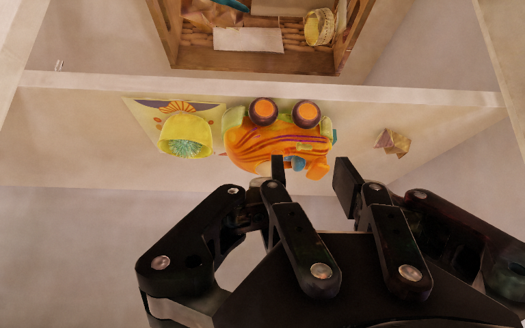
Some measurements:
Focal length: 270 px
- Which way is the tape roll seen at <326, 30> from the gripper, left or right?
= right
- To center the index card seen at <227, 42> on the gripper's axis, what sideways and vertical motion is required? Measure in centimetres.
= left by 9.2, then up by 7.0
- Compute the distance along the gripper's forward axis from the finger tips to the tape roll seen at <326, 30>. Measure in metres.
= 0.321
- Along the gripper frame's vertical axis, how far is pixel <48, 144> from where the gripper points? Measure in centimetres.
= down by 6.3
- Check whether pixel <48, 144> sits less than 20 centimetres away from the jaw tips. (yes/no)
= No.
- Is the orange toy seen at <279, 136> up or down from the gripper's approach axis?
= down
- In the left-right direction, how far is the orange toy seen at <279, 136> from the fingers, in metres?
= left by 0.013
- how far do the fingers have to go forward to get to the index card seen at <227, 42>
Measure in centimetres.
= 36.2
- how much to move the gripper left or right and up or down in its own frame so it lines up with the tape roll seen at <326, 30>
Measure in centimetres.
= right by 7.1, then up by 8.8
